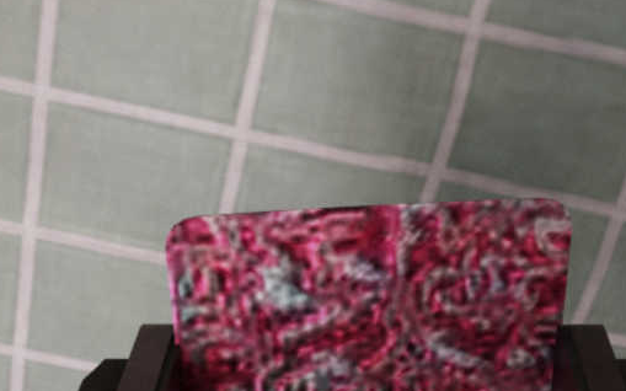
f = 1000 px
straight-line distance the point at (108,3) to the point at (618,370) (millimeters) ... 141
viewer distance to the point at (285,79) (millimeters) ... 230
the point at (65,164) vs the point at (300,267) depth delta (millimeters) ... 103
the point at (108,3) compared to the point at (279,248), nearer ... point at (279,248)
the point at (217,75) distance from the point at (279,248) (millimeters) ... 99
